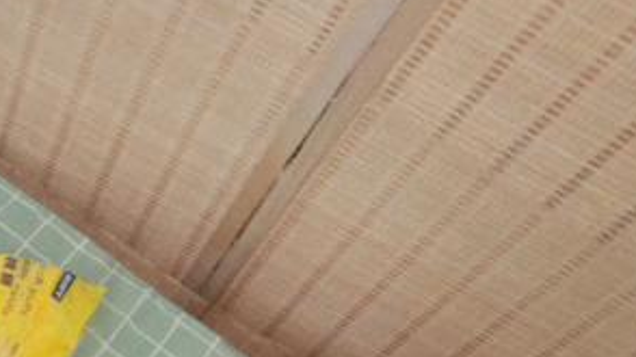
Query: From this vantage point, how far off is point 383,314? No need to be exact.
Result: 124 cm
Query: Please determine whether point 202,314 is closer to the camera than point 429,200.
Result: no
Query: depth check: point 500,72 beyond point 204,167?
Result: no
